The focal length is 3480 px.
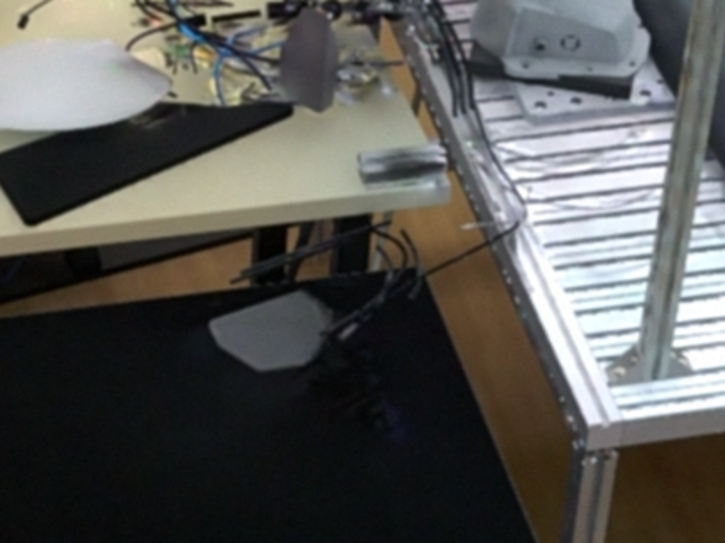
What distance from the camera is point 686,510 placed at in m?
4.822

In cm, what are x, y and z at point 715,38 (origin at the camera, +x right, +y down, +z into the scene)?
(36.3, -24.0, 358.9)

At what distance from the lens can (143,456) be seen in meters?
3.923

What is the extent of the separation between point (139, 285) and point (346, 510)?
1.282m

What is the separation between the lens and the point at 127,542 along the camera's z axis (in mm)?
3820

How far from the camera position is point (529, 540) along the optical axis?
386.4 centimetres

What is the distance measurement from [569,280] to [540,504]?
2.780ft

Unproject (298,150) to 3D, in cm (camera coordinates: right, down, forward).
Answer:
(-7.8, -14.7, 421.5)

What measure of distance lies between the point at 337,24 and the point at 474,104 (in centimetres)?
26.1

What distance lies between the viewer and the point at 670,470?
4.879 metres

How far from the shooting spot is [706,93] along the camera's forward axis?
363.5cm

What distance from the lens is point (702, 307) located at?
4002mm

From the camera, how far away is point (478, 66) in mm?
4266

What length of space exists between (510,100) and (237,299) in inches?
16.99

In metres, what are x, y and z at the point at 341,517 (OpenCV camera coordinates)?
(-0.024, 0.273, 3.872)

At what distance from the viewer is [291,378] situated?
13.250 feet
